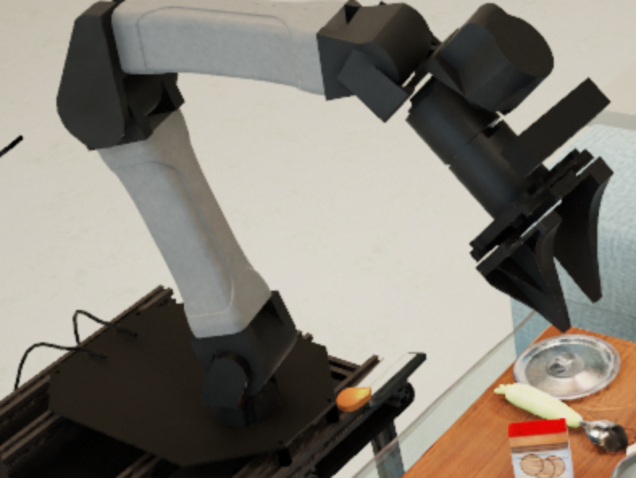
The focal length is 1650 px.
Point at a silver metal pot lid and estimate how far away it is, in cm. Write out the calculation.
Location: (564, 356)
Opposite edges: (513, 367), (619, 367)
Span in the image = 619 - 513 = 106 px
Physical span ≈ 10.1 cm
Distance = focal length * physical span / span in the image = 1650 * 10.1 / 106 = 157.2 cm
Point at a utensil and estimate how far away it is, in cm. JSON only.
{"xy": [604, 436], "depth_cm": 143.5}
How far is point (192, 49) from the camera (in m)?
1.29
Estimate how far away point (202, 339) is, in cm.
144.9
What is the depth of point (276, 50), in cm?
125.6
